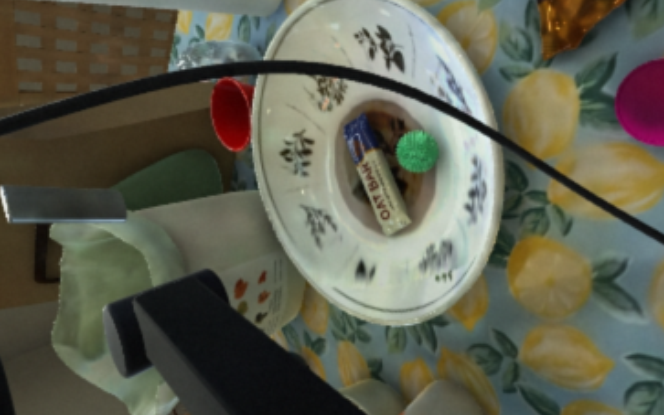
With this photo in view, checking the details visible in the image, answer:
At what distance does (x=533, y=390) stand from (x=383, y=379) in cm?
21.6

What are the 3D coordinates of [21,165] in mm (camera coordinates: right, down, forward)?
(-337, -55, 538)

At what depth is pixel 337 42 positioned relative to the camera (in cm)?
42.9

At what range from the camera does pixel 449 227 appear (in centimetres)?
39.4

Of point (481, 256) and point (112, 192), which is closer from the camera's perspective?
point (112, 192)

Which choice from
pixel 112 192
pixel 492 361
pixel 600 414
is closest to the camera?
pixel 112 192

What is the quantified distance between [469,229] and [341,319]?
29.7cm

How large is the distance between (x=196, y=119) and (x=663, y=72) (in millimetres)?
560

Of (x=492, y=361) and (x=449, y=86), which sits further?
(x=492, y=361)

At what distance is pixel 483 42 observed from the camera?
33.6cm

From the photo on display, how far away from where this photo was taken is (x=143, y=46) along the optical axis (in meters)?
1.16

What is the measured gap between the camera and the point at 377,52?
40.3 cm

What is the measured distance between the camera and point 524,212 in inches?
14.00

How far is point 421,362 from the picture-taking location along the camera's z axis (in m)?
0.51

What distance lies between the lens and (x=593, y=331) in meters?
0.34

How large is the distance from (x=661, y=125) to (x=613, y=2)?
0.09 meters

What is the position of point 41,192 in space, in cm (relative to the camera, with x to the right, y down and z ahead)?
(-8.9, -0.7, 15.3)
